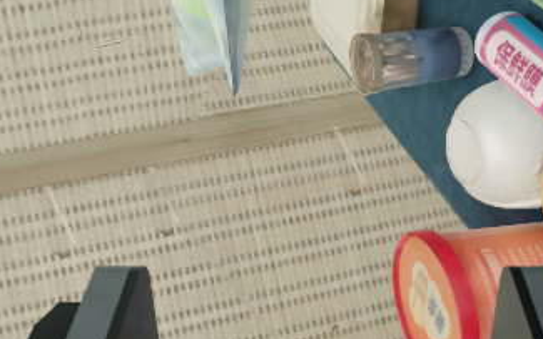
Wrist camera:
Judging by depth only, is the green plastic packet @ (x=211, y=29) nearer to the viewer than point (x=258, y=263)? Answer: Yes.
Guess how far point (x=92, y=121) is from the lens. Round it. Answer: 1.2 m.
Please give distance of point (x=254, y=69) from the green plastic packet @ (x=211, y=29). Round it. Answer: 1.0 m.
How far away does point (x=351, y=167) sit from the point where this was shot? Round it. Answer: 1.3 m.
How far from the camera would you say point (x=254, y=69) is? Round it. Answer: 1.2 m.
How far into the scene is point (x=64, y=91), counting from the camera? Round it. Answer: 1.2 m.
Looking at this photo, what's the depth of point (x=132, y=227)? Round it. Answer: 1.2 m.
